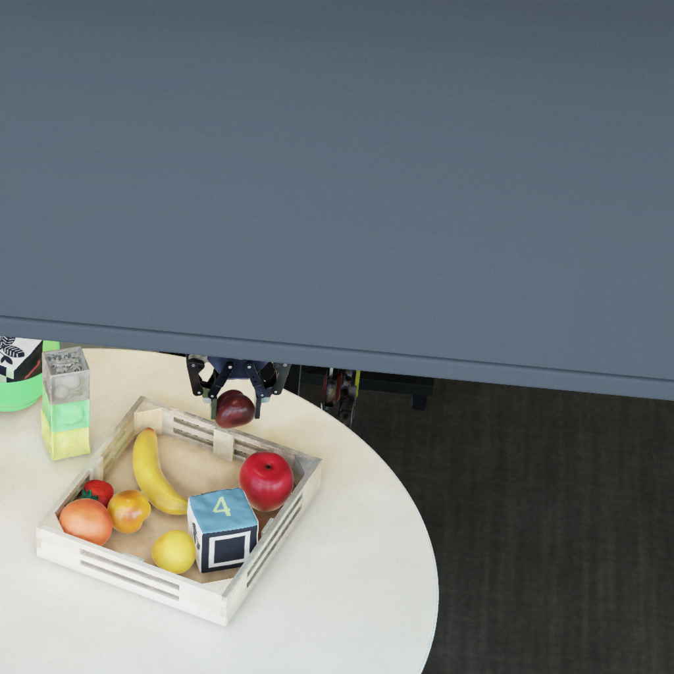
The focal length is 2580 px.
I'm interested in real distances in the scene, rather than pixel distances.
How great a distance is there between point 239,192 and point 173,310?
5.35 inches

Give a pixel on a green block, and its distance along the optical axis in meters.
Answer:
[73,410], 3.535 meters

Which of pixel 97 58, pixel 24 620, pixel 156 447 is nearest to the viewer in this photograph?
pixel 97 58

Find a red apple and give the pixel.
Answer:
[266,471]

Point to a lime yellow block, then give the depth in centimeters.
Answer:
[58,451], 357.9 centimeters

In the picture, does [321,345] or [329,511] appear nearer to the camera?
[321,345]

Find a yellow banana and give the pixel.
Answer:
(174,501)

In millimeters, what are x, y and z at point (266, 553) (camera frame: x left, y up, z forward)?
(93, -288, 3431)

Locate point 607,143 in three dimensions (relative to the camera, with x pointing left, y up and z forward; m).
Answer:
(-0.207, 0.149, 1.980)

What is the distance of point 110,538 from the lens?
3.46m

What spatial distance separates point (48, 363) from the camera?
3501mm

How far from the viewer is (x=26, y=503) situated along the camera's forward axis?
3.52m

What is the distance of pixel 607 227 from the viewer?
6.663 feet

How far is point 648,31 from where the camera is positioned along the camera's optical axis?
1913mm

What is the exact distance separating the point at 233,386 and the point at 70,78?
69.74 inches

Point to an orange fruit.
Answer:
(122, 503)

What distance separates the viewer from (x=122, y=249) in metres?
2.08

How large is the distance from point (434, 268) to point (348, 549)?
145.8 cm

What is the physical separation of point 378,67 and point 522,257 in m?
0.21

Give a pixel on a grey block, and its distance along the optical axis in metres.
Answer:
[72, 382], 3.499 metres

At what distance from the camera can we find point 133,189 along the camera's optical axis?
6.699 feet

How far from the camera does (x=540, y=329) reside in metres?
2.10
